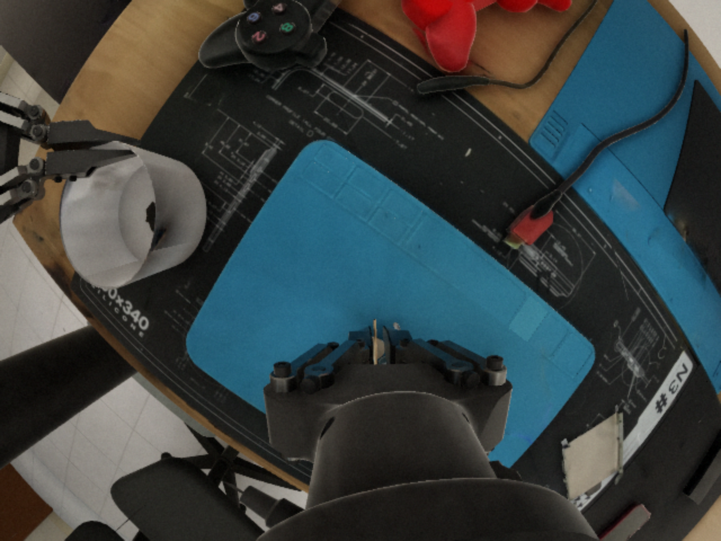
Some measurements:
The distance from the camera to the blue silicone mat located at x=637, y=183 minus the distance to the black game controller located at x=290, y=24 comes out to 0.06m.
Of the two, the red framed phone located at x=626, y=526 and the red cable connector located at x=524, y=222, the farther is the red framed phone.
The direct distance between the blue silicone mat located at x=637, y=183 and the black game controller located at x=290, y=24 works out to 0.31m.
